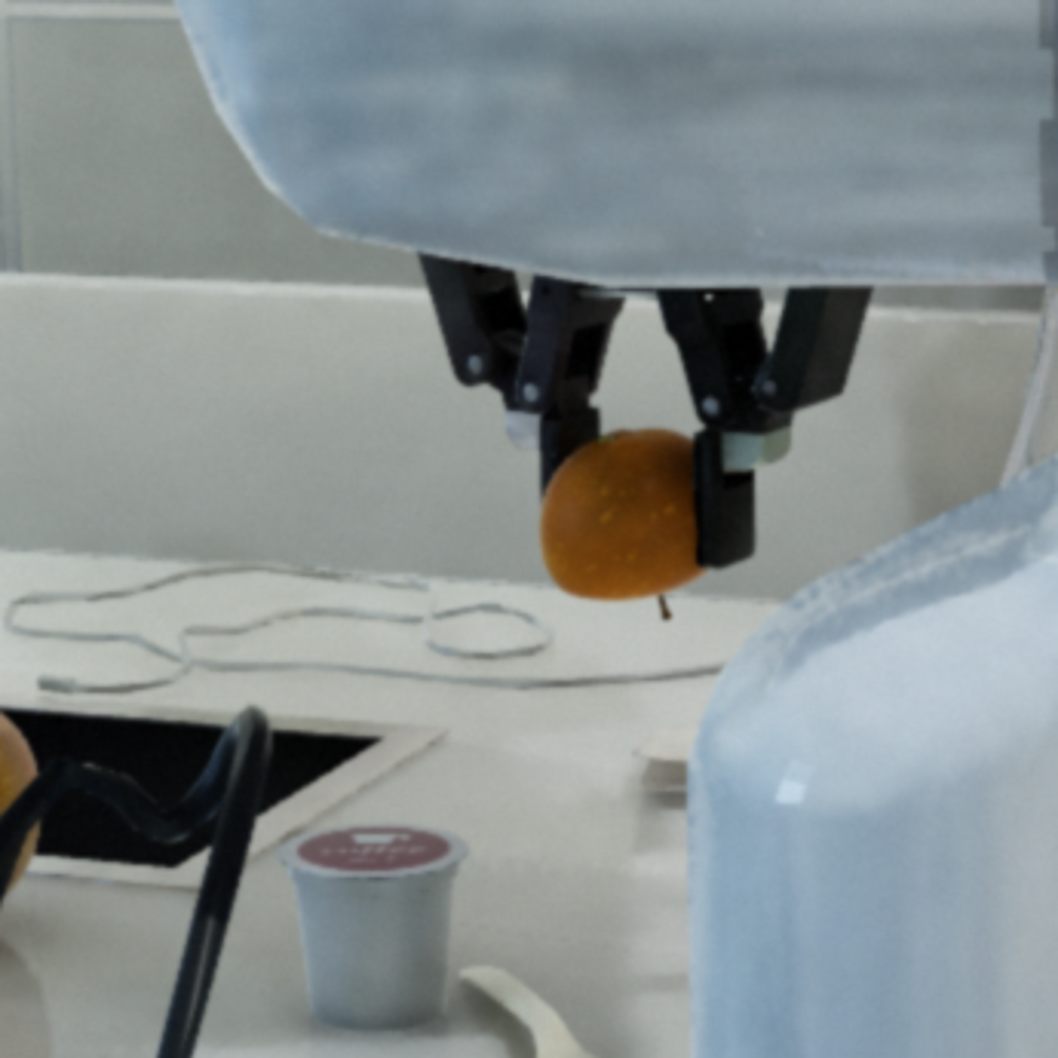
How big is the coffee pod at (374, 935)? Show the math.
Real span ≈ 5.7 cm
Edge pixels: (374, 825), (374, 1029)
Span in pixels = 1029 - 825 = 204 px
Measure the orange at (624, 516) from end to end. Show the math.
Real span ≈ 4.6 cm
Edge pixels: (624, 429), (624, 600)
Span in pixels = 600 - 429 = 171 px
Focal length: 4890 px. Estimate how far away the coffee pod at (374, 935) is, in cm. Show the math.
Depth = focal length * real span / span in pixels = 4890 * 5.7 / 204 = 136.6 cm
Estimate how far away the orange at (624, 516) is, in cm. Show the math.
Depth = focal length * real span / span in pixels = 4890 * 4.6 / 171 = 131.5 cm
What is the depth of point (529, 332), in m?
1.319
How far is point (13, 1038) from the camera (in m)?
1.296
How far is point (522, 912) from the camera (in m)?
1.386
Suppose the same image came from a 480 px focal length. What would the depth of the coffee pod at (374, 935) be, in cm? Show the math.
Depth = focal length * real span / span in pixels = 480 * 5.7 / 204 = 13.4 cm
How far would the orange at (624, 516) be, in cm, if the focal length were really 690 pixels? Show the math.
Depth = focal length * real span / span in pixels = 690 * 4.6 / 171 = 18.6 cm
